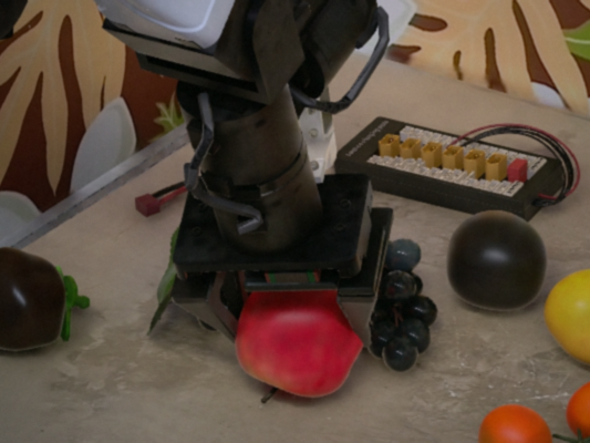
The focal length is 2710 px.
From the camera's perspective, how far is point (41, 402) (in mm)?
1541

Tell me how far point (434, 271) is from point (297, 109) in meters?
0.23

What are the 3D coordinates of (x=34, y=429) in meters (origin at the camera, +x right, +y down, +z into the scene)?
(-0.145, 0.116, 1.518)

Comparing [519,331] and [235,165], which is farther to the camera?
[519,331]

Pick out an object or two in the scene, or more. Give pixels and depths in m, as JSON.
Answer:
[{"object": "black power board", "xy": [454, 175], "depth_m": 1.729}]

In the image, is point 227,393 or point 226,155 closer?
point 226,155

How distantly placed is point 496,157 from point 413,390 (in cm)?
23.6

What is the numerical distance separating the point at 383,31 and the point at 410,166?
11.50 inches

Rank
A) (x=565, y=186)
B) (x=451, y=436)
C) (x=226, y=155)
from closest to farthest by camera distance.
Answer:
(x=226, y=155) < (x=451, y=436) < (x=565, y=186)

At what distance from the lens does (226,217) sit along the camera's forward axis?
1441 mm

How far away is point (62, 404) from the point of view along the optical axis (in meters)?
1.54

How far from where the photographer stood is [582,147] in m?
1.79

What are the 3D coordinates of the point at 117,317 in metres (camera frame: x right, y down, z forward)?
(-0.106, 0.057, 1.619)

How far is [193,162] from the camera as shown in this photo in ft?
4.54

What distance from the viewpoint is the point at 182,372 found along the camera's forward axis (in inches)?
61.59

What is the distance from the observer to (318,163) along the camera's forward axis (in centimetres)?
148.1

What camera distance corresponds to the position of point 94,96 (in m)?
1.81

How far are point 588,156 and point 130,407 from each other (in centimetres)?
40.3
